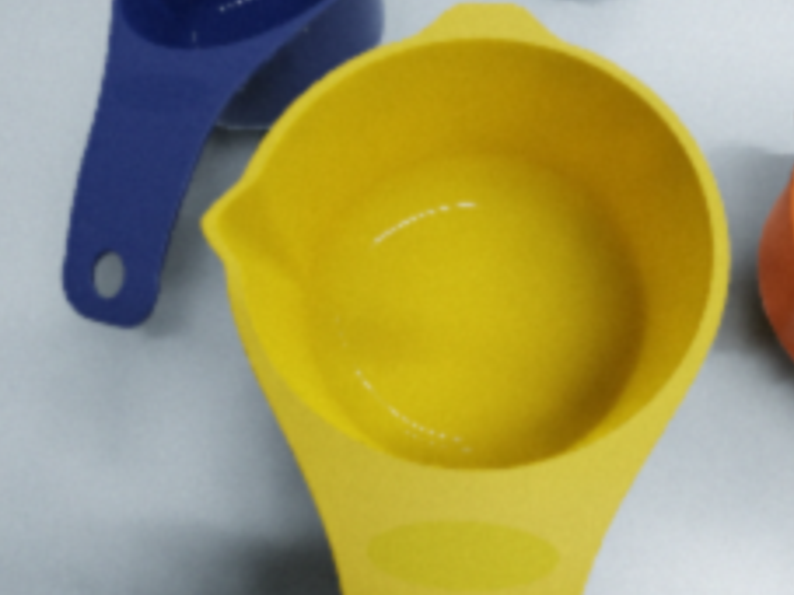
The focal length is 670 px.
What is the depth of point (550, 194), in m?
0.159
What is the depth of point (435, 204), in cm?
16.2
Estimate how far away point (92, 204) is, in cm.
13.5
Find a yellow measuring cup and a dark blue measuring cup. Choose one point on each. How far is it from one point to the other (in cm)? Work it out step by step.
Yellow measuring cup: at (435, 183), depth ≈ 16.0 cm
Dark blue measuring cup: at (183, 19), depth ≈ 18.4 cm
Gap in the image plane ≈ 10.6 cm
Depth gap = 18.4 - 16.0 = 2.4 cm
Straight-line distance = √(gap in the image plane² + depth gap²) = √(10.6² + 2.4²) = 10.9 cm
